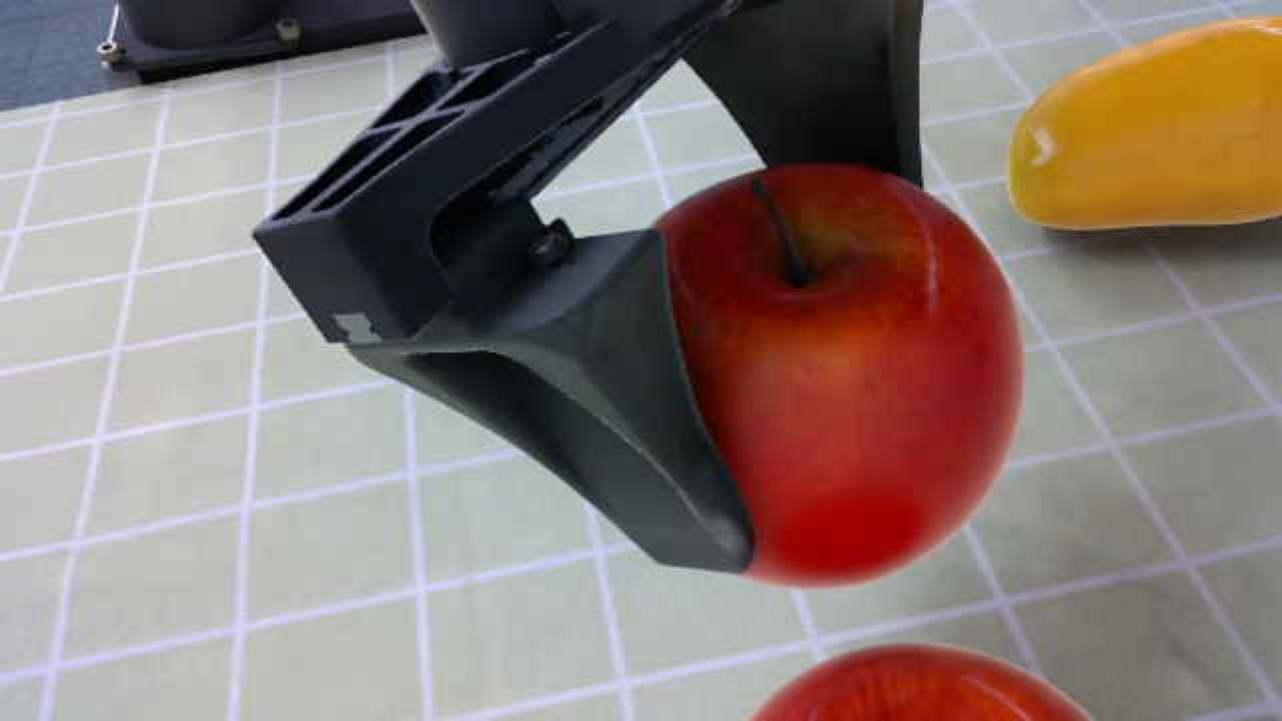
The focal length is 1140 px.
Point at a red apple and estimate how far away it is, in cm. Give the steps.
Location: (774, 299)
Endpoints: (805, 162), (909, 566)
Apparent size = √((909 - 805)² + (566 - 162)²) = 417 px
True size ≈ 7.4 cm
Depth = focal length × true size / apparent size = 1140 × 7.4 / 417 = 20.2 cm
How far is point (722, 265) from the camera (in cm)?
19.3
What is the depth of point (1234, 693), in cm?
25.8
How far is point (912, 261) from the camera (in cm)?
18.9
